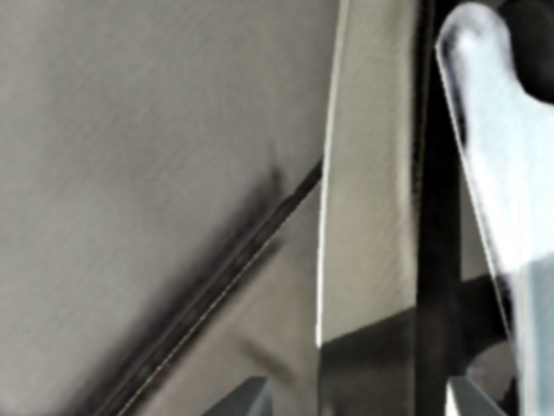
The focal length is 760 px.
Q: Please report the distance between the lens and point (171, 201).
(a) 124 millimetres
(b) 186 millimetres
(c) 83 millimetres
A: (a) 124 millimetres
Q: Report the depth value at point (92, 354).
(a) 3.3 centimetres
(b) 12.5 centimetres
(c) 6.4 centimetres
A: (b) 12.5 centimetres
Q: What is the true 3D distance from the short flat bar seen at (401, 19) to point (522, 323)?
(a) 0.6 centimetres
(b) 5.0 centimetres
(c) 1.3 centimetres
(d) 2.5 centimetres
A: (b) 5.0 centimetres
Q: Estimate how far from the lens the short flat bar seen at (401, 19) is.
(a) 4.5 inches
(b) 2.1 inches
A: (a) 4.5 inches
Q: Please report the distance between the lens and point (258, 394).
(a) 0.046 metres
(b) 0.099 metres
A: (b) 0.099 metres
